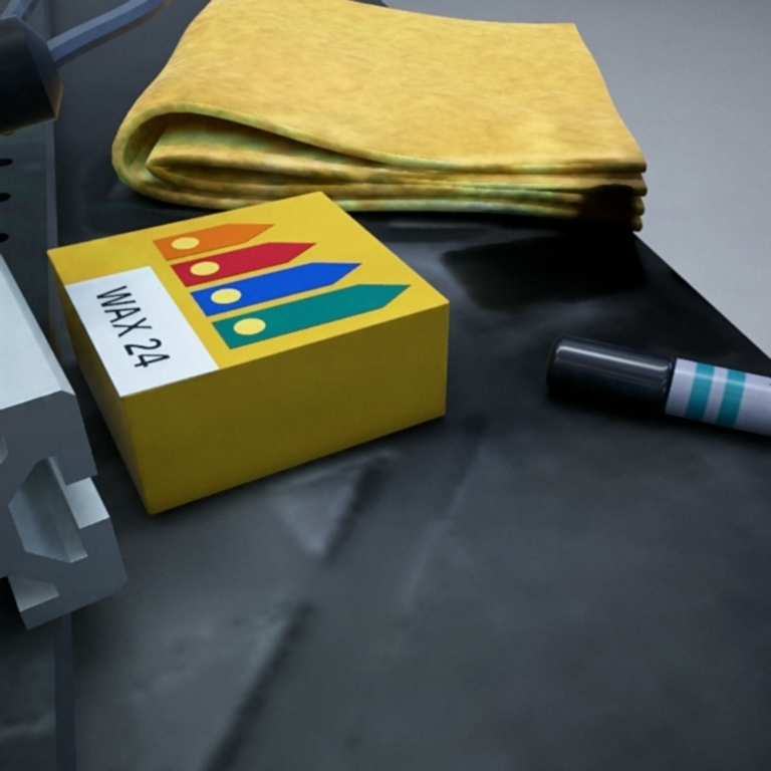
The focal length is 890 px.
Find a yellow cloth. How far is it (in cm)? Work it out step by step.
Pixel: (243, 89)
Endpoints: (139, 97), (623, 123)
Span in pixels = √((623 − 139)² + (123 − 97)²) = 485 px
Actual span ≈ 15.0 cm
Depth = focal length × actual span ÷ span in pixels = 890 × 15.0 ÷ 485 = 27.5 cm
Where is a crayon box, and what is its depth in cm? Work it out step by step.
Pixel: (202, 305)
Endpoints: (89, 386), (417, 274)
Span in pixels = √((417 − 89)² + (386 − 274)²) = 347 px
Actual span ≈ 7.0 cm
Depth = focal length × actual span ÷ span in pixels = 890 × 7.0 ÷ 347 = 18.0 cm
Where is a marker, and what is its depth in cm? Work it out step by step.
Pixel: (576, 365)
Endpoints: (656, 412), (668, 356)
Span in pixels = √((668 − 656)² + (412 − 356)²) = 57 px
Actual span ≈ 1.2 cm
Depth = focal length × actual span ÷ span in pixels = 890 × 1.2 ÷ 57 = 18.7 cm
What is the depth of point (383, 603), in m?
0.154
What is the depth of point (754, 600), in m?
0.154
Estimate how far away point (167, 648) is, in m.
0.147
